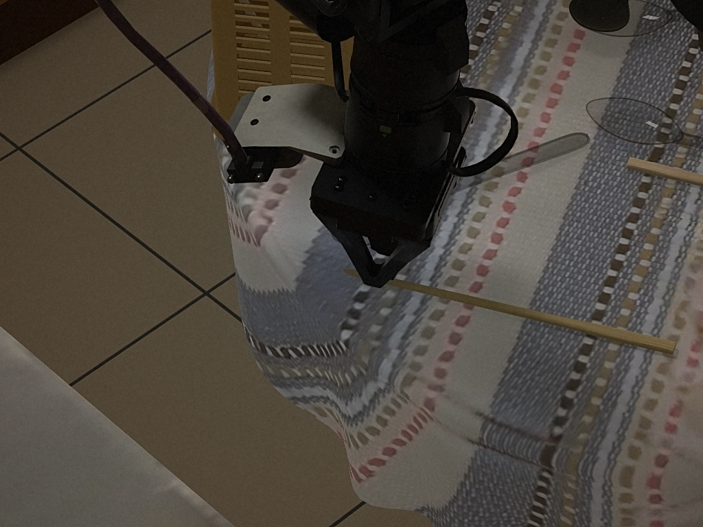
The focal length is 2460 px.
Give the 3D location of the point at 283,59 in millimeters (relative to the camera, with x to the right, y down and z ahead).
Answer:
(-40, -119, 1439)

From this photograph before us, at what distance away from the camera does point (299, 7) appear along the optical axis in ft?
4.23

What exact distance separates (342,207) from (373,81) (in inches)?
3.04

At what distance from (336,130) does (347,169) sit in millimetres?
25

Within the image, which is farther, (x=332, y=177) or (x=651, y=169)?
(x=651, y=169)

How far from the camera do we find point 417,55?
124.9 centimetres

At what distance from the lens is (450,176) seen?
4.383 ft

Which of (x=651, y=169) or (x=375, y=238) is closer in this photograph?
(x=375, y=238)

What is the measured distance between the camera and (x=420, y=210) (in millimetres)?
1310

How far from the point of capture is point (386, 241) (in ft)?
4.33

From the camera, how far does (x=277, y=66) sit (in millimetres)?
1443

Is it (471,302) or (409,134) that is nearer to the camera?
(409,134)

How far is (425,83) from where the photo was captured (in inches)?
49.82

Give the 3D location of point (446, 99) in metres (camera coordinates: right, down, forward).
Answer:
(0.050, -0.086, 1.288)

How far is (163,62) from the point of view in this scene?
129.9 cm

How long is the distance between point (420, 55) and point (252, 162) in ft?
0.46

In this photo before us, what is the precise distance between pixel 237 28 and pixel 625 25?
0.27 metres
